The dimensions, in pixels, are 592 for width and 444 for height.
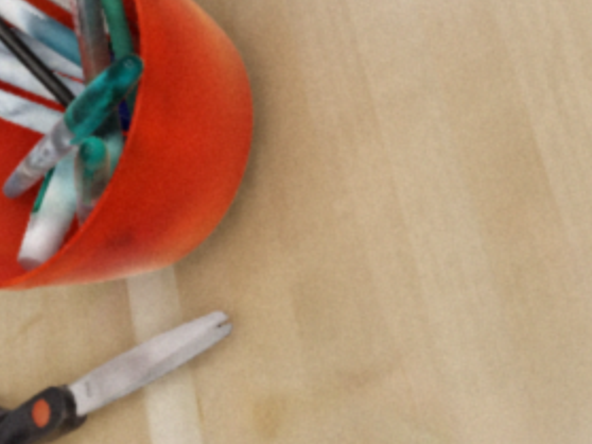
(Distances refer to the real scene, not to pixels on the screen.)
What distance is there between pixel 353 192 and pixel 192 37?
0.259ft

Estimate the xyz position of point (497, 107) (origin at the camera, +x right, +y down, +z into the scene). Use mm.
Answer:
(66, -38, 373)

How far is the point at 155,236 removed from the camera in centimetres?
39.7

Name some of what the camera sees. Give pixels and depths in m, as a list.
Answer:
- green capped marker (39,158): 0.417 m
- black pen (45,75): 0.421 m

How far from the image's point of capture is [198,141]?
15.28 inches

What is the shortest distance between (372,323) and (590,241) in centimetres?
8.1

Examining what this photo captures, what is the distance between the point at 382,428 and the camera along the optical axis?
1.250ft

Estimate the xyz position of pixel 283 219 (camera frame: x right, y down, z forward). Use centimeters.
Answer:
(-0.5, -0.1, 41.9)

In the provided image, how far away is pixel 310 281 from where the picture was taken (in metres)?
0.408

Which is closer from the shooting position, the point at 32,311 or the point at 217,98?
the point at 217,98

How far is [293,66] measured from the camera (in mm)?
427

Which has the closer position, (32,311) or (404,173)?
(404,173)

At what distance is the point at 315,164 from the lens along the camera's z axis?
1.359 ft

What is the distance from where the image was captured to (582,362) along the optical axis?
34.4 cm

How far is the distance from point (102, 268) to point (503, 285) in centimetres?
13.7

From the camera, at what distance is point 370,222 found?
396 millimetres

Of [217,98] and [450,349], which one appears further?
[217,98]

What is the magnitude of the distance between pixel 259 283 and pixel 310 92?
0.073 metres
